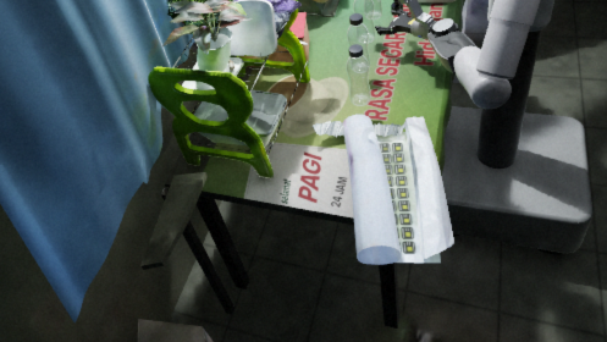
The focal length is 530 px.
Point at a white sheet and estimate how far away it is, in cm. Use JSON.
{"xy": [396, 164], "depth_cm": 143.6}
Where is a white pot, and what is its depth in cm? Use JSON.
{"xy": [219, 43], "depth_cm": 135.5}
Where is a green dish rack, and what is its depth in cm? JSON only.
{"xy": [160, 83], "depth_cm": 137.4}
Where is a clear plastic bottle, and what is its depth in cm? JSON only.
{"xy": [363, 92], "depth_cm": 158.2}
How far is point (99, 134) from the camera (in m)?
1.162
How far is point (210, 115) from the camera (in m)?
1.522
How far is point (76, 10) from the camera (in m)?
1.064
